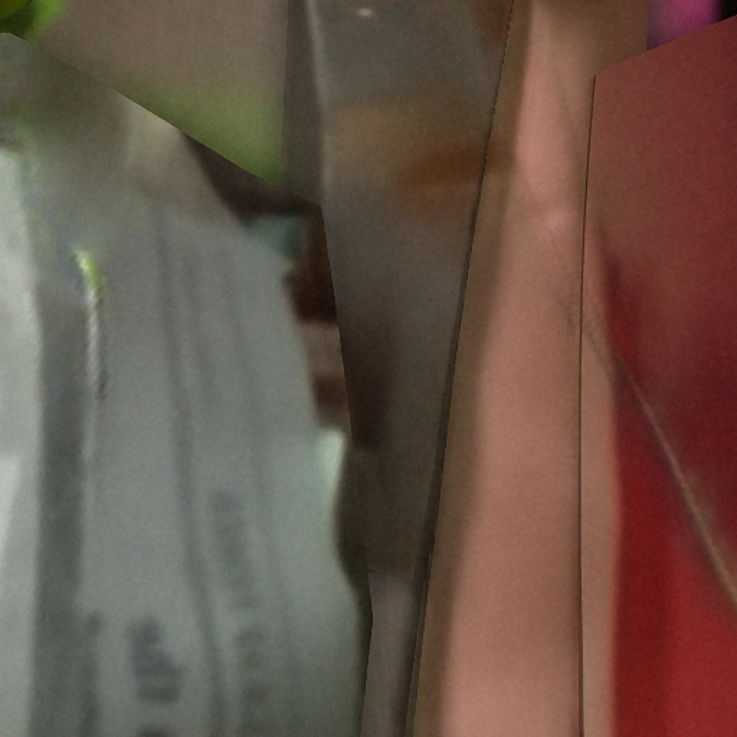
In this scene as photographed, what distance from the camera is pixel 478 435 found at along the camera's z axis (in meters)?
0.184

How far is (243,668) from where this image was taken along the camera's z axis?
0.550ft

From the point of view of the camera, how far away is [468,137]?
203mm

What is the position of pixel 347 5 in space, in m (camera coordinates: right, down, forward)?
(-0.005, -0.089, 0.208)

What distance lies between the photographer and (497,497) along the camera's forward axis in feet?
0.594

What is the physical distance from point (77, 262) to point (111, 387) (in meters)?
0.026

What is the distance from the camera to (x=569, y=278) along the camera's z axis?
0.195 metres

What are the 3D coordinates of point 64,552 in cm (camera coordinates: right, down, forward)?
(-6.0, 3.6, 16.6)

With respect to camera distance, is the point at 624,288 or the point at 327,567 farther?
the point at 624,288

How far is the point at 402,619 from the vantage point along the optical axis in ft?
0.588

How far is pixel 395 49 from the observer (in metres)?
0.206

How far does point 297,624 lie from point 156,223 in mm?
87

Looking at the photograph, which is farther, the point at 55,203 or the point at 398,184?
the point at 398,184

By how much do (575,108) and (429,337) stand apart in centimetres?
6.9

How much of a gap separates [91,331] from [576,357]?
10.5 centimetres

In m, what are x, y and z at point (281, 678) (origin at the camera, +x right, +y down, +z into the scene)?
(-0.017, 0.061, 0.168)

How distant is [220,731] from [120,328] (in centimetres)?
8.2

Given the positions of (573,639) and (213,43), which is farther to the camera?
(213,43)

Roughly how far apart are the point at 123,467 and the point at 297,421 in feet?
0.119

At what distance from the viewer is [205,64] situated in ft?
0.672

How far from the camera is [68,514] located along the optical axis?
16.7 centimetres
